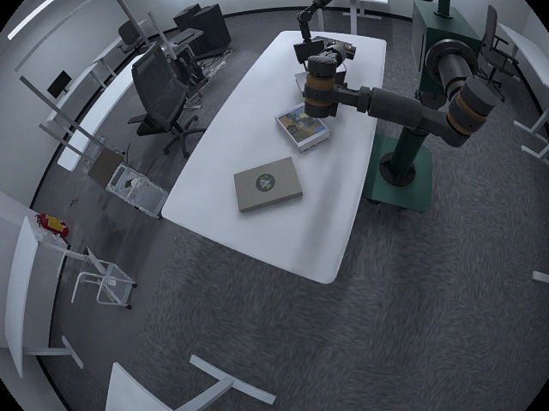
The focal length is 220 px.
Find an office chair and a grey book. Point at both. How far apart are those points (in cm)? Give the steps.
Office chair: at (159, 92), depth ~ 143.5 cm
Grey book: at (249, 184), depth ~ 84.7 cm
Gap across the image ~ 113.1 cm
Depth gap = 143.5 - 84.7 = 58.8 cm
Straight-line distance = sqrt(gap across the image**2 + depth gap**2) = sqrt(113.1**2 + 58.8**2) = 127.5 cm
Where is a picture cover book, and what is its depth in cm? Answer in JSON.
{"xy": [309, 131], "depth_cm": 87.2}
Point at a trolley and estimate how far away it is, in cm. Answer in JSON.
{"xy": [128, 286], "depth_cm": 152.3}
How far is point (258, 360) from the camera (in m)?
1.222
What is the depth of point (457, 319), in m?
1.008
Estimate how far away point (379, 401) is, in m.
0.935
